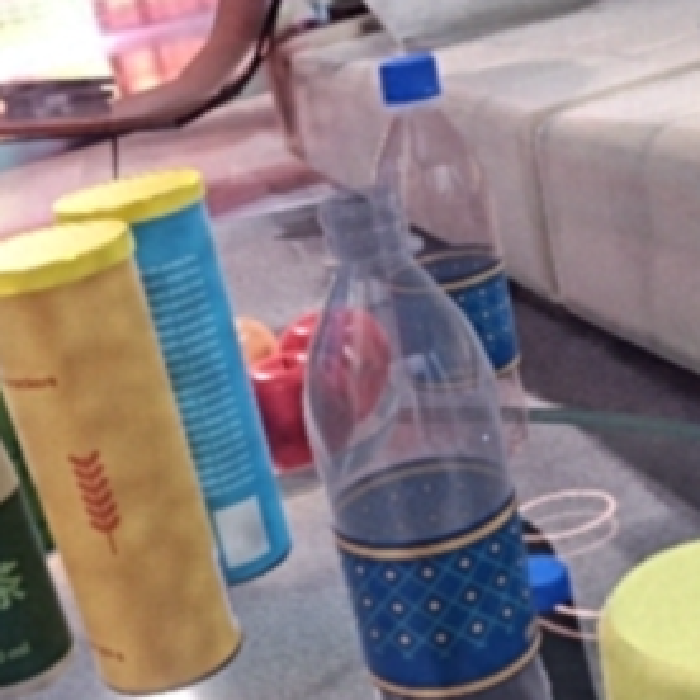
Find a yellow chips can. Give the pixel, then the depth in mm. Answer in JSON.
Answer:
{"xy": [105, 490], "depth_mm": 544}

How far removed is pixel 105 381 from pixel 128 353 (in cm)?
1.5

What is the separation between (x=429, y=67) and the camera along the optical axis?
2.192 feet

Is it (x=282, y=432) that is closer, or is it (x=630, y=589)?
(x=630, y=589)

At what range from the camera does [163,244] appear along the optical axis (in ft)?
1.995

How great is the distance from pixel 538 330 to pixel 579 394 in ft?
0.978

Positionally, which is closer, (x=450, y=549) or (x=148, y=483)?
(x=450, y=549)

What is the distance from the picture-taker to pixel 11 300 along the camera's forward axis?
519mm

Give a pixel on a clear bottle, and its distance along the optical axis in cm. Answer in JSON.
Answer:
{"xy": [419, 407], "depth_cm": 39.6}

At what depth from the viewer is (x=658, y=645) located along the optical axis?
12.7cm

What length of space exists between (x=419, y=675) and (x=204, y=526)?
17.8 cm

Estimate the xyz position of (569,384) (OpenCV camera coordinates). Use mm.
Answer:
(312, 48, 1833)

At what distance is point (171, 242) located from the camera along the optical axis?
610mm

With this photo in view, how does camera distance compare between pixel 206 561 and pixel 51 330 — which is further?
pixel 206 561

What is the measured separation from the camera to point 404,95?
669 mm

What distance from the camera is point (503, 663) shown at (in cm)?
42.9

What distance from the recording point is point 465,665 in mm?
424

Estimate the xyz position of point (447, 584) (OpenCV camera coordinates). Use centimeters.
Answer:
(3.2, 7.6, 41.4)
